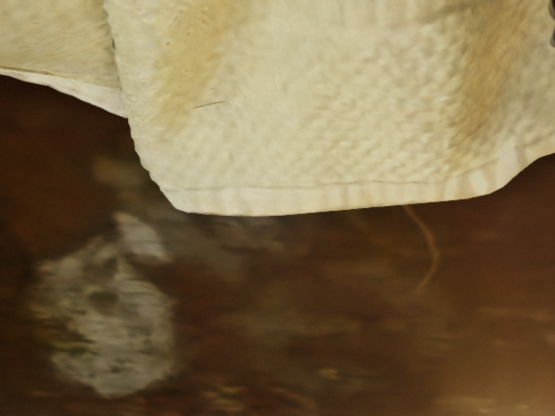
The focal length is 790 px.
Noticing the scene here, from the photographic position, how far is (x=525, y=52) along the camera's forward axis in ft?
0.625

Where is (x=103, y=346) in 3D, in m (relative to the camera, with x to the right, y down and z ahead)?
(-0.063, 0.050, 0.286)

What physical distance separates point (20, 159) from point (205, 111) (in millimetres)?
75

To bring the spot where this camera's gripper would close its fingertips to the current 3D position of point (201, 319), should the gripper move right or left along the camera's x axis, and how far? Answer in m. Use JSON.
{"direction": "left", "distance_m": 0.030}

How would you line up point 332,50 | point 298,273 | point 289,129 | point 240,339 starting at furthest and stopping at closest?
point 240,339, point 298,273, point 289,129, point 332,50

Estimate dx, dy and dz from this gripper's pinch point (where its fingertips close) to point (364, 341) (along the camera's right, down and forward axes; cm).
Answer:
(2.7, 2.2, 16.1)

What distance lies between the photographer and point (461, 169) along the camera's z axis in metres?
0.197

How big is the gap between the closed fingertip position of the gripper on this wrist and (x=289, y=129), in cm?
8.5

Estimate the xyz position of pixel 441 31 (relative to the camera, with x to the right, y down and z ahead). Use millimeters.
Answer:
(34, -36, 163)

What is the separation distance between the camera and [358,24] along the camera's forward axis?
0.522 feet

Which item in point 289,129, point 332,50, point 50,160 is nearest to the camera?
point 332,50

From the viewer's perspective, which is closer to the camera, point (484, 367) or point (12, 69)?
point (12, 69)

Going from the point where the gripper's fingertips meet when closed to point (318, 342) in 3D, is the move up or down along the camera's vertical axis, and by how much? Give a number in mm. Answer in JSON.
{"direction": "down", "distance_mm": 23}

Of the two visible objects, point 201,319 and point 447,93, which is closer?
point 447,93

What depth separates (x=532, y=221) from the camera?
241mm

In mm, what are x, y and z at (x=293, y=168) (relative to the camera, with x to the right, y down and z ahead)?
(4, -10, 199)

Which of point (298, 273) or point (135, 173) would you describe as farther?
point (298, 273)

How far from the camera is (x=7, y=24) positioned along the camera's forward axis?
0.165 metres

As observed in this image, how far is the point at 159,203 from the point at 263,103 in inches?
2.79

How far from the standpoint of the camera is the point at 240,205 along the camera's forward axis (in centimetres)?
21.1

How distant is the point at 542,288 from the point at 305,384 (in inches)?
3.63

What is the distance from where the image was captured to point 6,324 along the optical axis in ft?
0.923

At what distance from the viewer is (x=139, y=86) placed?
0.175 m

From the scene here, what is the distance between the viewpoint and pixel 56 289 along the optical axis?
0.884 ft

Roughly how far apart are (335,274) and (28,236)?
0.331 feet

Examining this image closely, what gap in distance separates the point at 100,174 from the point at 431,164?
102 mm
